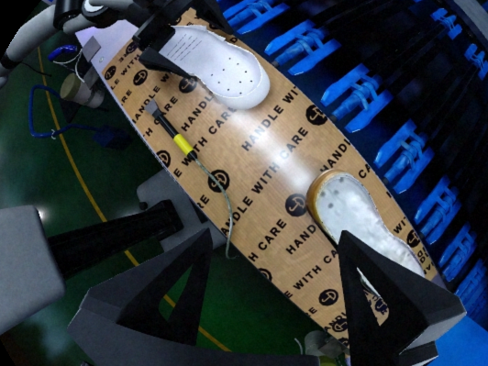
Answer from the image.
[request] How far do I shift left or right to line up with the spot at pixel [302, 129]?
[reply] 1.4 inches right.
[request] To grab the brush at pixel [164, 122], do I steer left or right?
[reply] Left.
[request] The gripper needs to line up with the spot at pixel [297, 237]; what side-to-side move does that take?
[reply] 1.3 inches right.
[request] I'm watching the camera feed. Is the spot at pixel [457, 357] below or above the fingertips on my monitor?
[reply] Below.
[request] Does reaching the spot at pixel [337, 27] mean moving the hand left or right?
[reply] Right.
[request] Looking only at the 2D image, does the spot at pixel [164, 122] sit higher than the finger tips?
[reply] Yes.
